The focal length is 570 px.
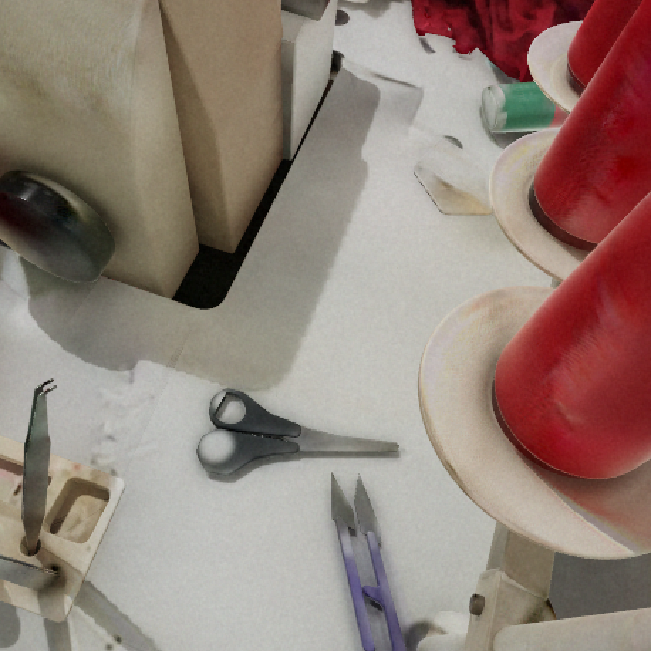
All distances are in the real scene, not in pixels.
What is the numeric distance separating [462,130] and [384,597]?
15.56 inches

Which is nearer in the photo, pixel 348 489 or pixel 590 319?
pixel 590 319

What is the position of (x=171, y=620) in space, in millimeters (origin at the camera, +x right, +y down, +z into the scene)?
(-82, 156, 308)

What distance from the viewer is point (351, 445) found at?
0.358 m

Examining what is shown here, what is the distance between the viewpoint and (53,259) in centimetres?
36.3

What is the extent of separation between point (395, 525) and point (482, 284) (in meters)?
0.192

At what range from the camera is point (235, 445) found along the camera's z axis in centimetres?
35.1

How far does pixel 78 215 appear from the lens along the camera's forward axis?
1.096 feet

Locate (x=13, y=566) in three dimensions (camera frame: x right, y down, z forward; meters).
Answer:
(-0.142, 0.110, 0.266)

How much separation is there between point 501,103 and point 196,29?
28.8 cm

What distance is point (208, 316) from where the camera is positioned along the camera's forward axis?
0.400 m

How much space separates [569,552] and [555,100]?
278 mm

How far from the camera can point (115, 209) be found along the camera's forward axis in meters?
0.343

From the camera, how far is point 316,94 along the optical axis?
52.7 centimetres

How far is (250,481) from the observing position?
13.67 inches

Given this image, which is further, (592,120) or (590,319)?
(592,120)

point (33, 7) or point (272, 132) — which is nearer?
point (33, 7)
